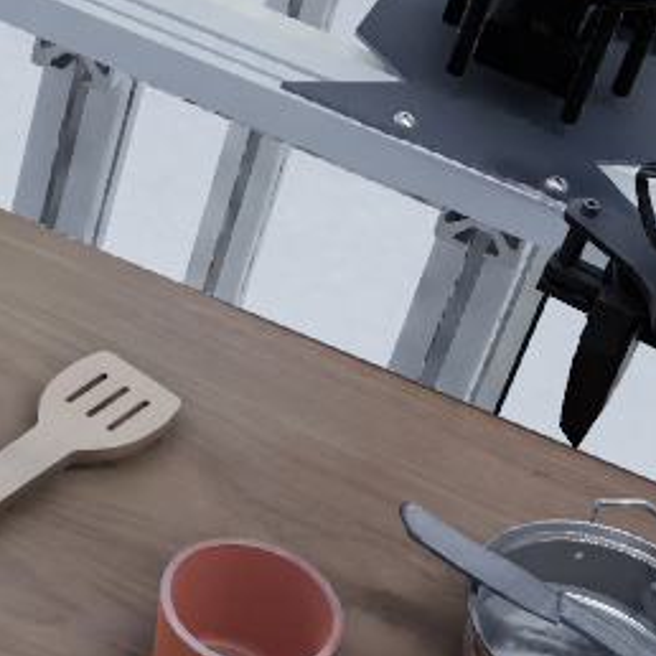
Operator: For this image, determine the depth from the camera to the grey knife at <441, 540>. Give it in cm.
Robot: 79.7 centimetres
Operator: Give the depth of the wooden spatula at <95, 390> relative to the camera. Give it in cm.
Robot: 85.6 centimetres
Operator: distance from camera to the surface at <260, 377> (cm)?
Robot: 90.3 centimetres
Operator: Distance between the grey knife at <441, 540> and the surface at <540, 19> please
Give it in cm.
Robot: 27.2 centimetres
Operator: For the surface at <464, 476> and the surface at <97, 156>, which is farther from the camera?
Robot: The surface at <97, 156>
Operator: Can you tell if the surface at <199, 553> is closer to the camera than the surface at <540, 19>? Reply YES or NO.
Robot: YES
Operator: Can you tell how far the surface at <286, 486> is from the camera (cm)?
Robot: 85.8 centimetres
